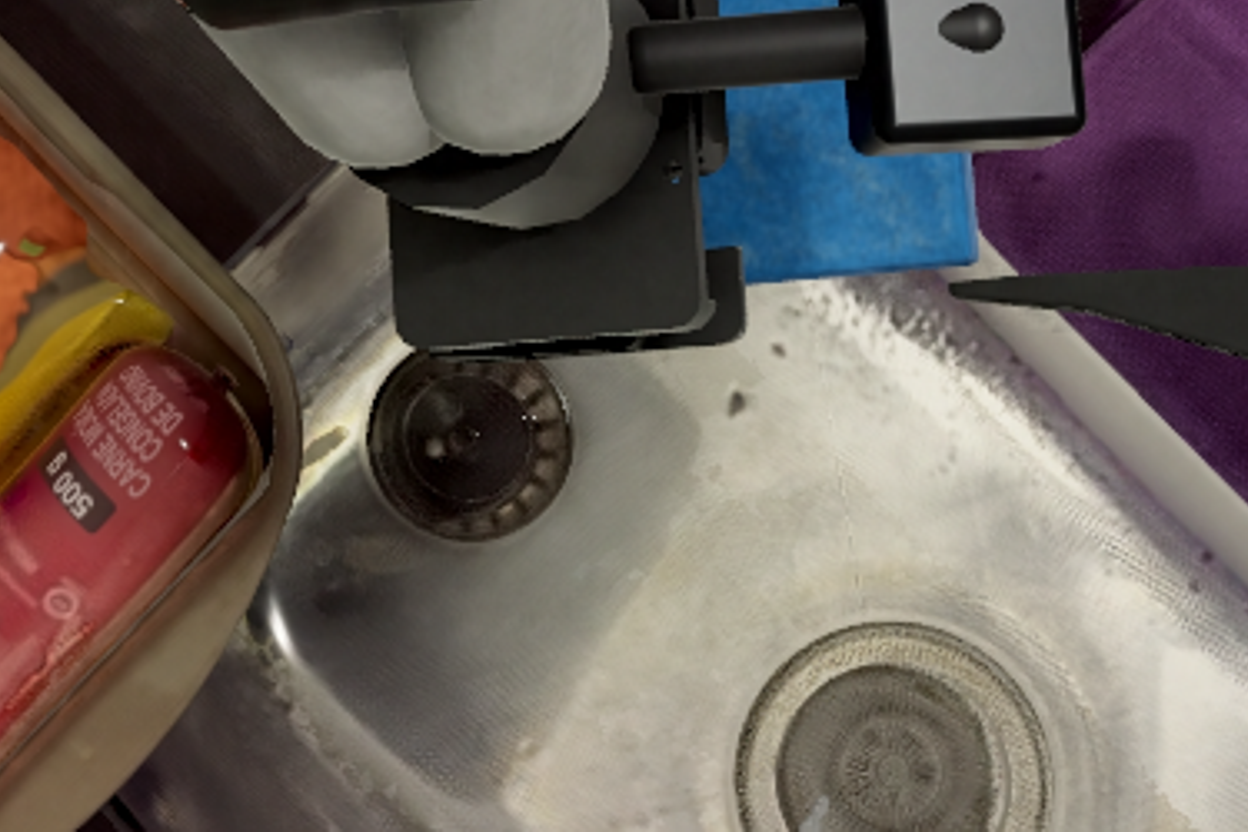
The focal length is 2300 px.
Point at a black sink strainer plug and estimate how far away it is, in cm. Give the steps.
Location: (490, 417)
Edge pixels: (366, 439), (572, 458)
Size in pixels = sqrt((572 - 366)**2 + (458 - 439)**2) = 207 px
Actual size ~ 8.2 cm
Distance from the camera = focal length * actual size / size in pixels = 2300 * 8.2 / 207 = 91.1 cm
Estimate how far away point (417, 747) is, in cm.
91.1
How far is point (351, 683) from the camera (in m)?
0.917
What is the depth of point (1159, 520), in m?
0.869
